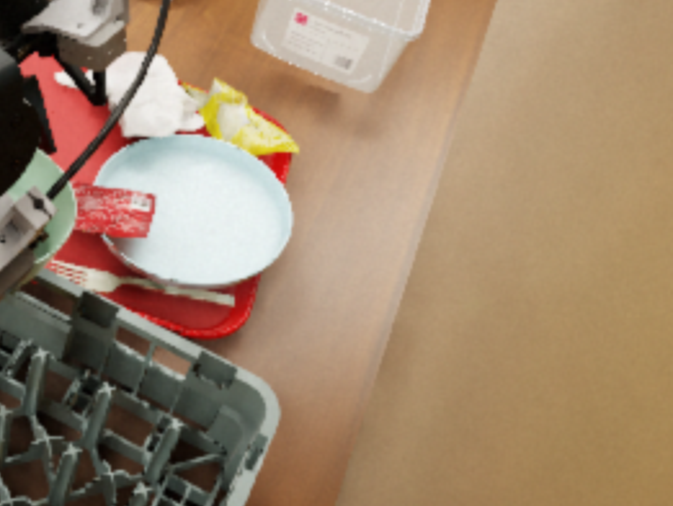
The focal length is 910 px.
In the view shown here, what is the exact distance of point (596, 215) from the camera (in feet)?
1.57

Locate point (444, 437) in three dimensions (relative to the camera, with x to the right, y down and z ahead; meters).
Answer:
(0.057, 0.104, 0.542)

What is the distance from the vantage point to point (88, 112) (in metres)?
0.89

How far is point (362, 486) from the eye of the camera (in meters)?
0.68

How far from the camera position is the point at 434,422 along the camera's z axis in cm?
57.8

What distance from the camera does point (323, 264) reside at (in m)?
0.89

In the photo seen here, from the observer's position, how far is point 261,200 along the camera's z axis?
34.58 inches

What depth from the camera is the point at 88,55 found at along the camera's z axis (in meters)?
0.65

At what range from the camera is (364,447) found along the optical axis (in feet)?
2.40

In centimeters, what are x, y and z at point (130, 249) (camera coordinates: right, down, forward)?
(-18.5, -0.3, 79.9)

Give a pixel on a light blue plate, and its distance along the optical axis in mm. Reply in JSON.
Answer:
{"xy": [194, 220], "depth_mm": 841}

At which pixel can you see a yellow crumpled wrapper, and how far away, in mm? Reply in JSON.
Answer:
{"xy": [241, 132], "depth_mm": 913}
